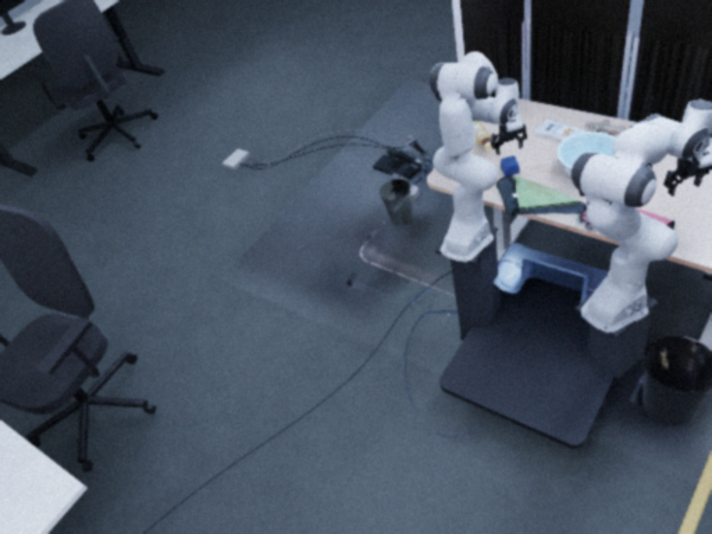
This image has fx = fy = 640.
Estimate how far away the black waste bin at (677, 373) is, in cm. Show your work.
True size ≈ 35.2 cm
Edge pixels: (677, 336), (677, 425)
Size in pixels = 425 - 336 = 89 px
Distance from the camera = focal length * true size / size in pixels = 640 * 35.2 / 89 = 253.1 cm
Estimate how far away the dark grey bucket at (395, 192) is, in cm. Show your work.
True size ≈ 25.6 cm
Edge pixels: (395, 179), (397, 225)
Size in pixels = sqrt((397 - 395)^2 + (225 - 179)^2) = 46 px
Distance from the camera = focal length * true size / size in pixels = 640 * 25.6 / 46 = 356.2 cm
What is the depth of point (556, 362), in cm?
263.6
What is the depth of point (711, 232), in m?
2.287
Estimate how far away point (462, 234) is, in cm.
241.0
